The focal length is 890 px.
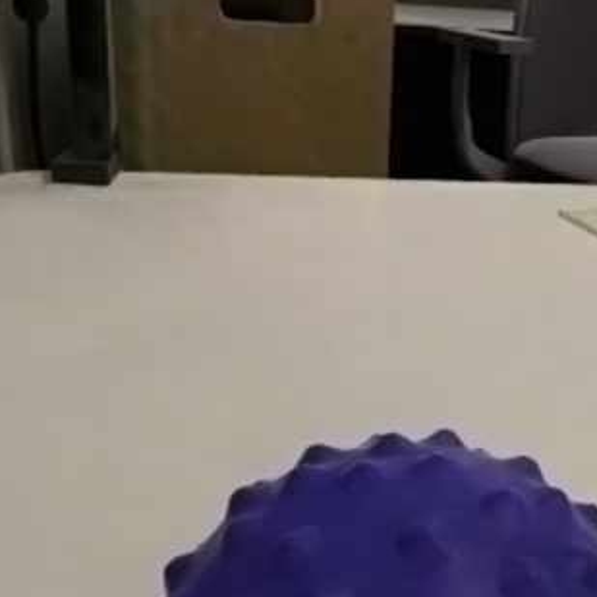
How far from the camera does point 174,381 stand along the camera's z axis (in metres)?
0.35

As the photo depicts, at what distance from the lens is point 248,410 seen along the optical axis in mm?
327

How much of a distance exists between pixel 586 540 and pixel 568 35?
1.89m

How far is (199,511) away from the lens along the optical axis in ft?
0.88

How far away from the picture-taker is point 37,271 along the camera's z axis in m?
0.47

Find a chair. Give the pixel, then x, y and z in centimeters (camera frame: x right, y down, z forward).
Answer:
[561, 14], at (54.8, -59.1, 181.0)

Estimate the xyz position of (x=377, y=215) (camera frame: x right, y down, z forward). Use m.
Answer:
(0.053, -0.053, 0.578)

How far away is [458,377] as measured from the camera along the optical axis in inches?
13.85

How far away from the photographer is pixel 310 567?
0.12 m

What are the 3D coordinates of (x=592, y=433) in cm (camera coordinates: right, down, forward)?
(10.6, 4.9, 30.8)

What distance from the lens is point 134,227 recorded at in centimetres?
54.2

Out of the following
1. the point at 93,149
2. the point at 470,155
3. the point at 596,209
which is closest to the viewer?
the point at 596,209

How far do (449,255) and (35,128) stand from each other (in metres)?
0.32

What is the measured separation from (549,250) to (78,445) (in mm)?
312

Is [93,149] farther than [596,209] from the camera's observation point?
Yes

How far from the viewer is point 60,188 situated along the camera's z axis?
622 millimetres

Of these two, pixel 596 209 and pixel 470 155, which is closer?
pixel 596 209

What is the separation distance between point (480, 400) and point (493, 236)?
0.739 feet
